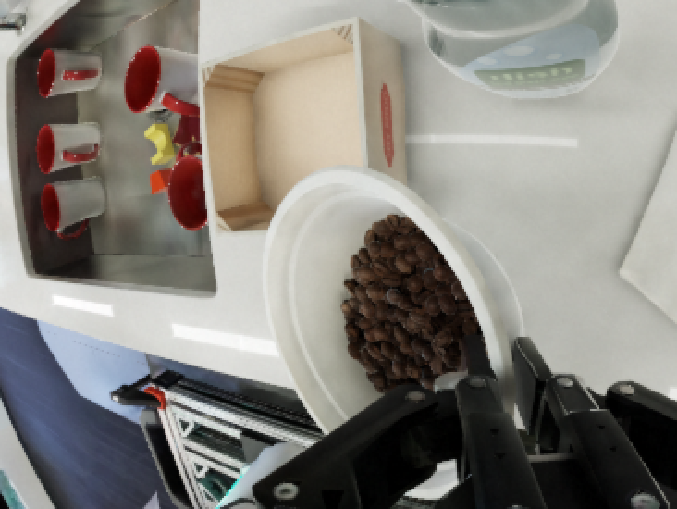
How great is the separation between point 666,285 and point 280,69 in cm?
32.5

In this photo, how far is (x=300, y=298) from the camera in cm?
24.2

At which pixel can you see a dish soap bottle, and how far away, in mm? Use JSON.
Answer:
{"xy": [522, 0], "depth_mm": 93}

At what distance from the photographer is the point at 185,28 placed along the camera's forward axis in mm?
600

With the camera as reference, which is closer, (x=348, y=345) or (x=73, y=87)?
(x=348, y=345)

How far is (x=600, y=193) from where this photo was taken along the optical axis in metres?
0.241

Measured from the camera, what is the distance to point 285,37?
25.8 centimetres

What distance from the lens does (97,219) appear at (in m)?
0.816

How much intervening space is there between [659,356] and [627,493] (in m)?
0.246

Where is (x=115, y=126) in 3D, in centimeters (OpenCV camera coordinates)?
(-42.3, -24.6, 73.2)

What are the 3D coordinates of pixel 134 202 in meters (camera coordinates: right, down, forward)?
(-0.375, -0.102, 0.741)

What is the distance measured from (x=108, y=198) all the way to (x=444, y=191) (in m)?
0.725

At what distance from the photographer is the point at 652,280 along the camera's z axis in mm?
229

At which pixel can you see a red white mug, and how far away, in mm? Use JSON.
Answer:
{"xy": [78, 63], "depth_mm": 659}

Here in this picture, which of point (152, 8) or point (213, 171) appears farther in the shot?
point (152, 8)

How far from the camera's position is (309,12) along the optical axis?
1.026 feet

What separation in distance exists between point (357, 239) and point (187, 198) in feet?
1.242

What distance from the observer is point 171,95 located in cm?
50.6

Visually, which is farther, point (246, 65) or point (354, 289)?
point (246, 65)
